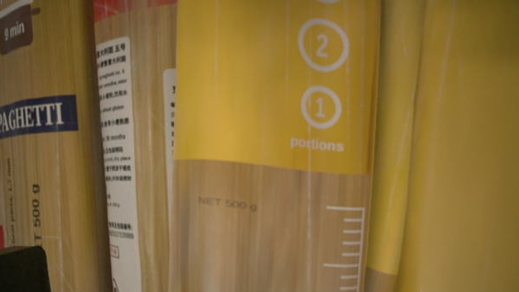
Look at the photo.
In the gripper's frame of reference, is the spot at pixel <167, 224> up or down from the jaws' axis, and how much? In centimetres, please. For the arm to point straight at the spot at pixel <167, 224>, its up/down shift in the gripper's own frame is 3.5 cm down.
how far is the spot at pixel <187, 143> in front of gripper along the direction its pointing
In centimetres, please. 7.4 cm ahead.
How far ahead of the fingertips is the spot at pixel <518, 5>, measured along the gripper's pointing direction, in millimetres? Still 70 mm.
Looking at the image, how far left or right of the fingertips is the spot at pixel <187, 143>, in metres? 0.029 m to the left to line up with the spot at pixel <187, 143>.
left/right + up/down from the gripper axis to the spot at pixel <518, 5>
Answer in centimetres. To line the gripper up with the spot at pixel <518, 5> in its own frame, it should move 7.2 cm to the right and 4.7 cm up.
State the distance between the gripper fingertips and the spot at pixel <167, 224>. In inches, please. About 4.1 in straight-line.
